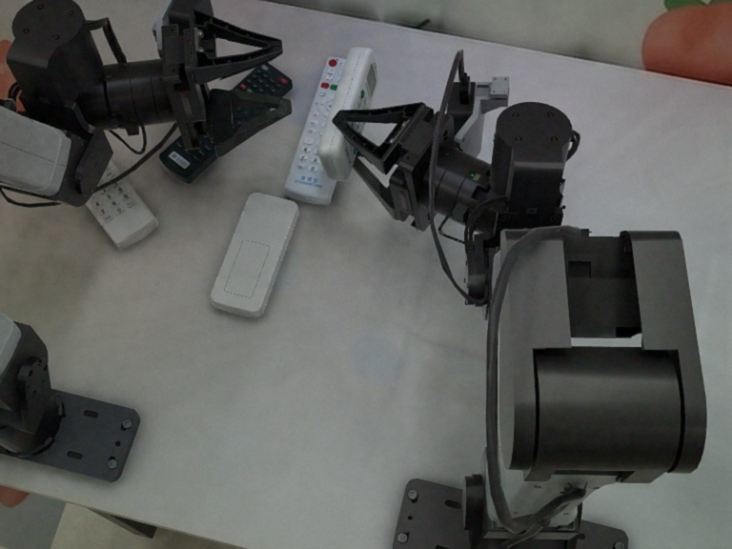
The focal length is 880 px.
> how far apart the point at [288, 38] and the white remote at [365, 78]
Options: 180mm | 256mm | 522mm | 366mm
256mm
> Determine whether the white remote at [365, 78] is positioned farther from the camera than the point at [543, 309].
Options: Yes | No
Yes
> Quick one: depth of the point at [288, 38]?
Options: 653mm | 1027mm
1027mm
> what is distance between the point at [658, 175] and the point at [14, 65]
Options: 1182mm | 638mm
638mm
> How far from the camera would you say the point at [658, 175] is?
Options: 938mm | 474mm
938mm
